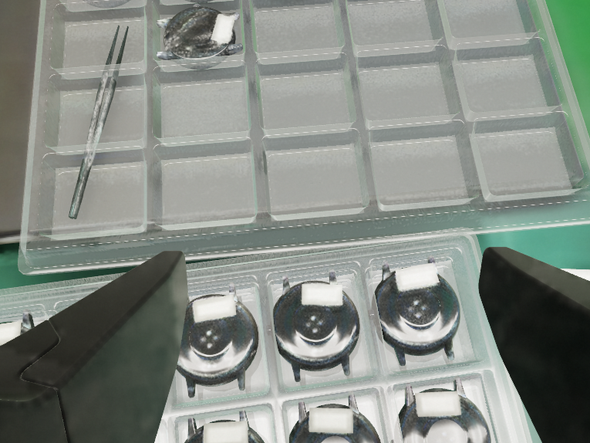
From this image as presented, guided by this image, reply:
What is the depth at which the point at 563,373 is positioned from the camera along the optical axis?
8.4cm

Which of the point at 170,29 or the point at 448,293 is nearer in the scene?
the point at 448,293

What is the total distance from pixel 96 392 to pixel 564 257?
0.315 m

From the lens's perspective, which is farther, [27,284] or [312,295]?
[27,284]

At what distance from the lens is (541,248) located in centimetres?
32.7

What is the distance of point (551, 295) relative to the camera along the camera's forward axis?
3.37 inches

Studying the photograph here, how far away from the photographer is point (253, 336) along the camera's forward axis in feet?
0.910

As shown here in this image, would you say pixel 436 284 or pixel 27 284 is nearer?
pixel 436 284

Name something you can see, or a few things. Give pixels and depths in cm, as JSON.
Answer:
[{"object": "watch", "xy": [345, 441], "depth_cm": 25.9}, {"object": "tweezers", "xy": [92, 138], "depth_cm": 32.5}]

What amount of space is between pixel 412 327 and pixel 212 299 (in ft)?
0.333

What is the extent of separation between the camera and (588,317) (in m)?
0.077

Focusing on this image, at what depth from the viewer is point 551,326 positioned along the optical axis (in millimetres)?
86

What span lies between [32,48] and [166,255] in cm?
31.5

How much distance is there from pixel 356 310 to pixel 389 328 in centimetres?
1.9

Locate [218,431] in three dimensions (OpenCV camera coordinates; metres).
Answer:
(-0.036, 0.098, 0.261)

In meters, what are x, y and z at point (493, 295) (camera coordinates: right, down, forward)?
(0.038, 0.014, 0.105)

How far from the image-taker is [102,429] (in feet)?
0.231

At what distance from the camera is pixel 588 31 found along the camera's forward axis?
0.391m
